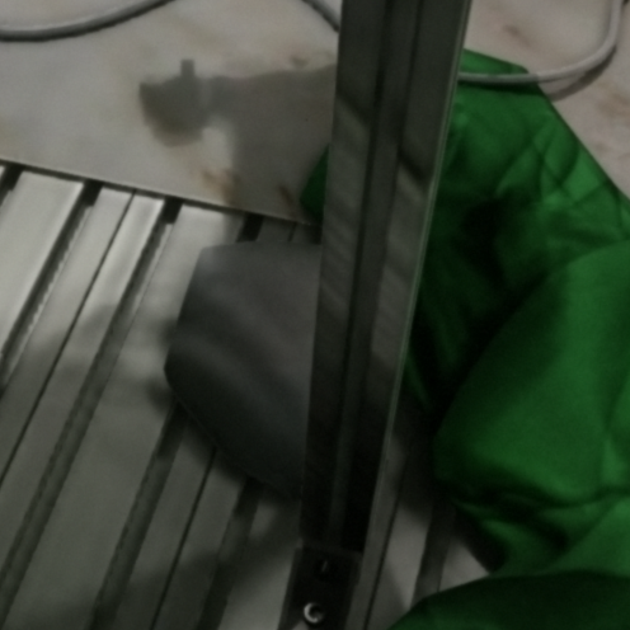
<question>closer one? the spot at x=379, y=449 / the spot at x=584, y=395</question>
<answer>The spot at x=379, y=449.</answer>
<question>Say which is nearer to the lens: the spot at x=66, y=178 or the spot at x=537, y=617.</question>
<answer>The spot at x=537, y=617.</answer>
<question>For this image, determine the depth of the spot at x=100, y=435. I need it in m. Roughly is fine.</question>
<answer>~0.61m.</answer>
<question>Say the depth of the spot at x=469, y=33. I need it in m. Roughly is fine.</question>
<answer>~0.78m.</answer>
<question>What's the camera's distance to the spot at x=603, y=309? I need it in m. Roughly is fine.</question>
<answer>~0.61m.</answer>
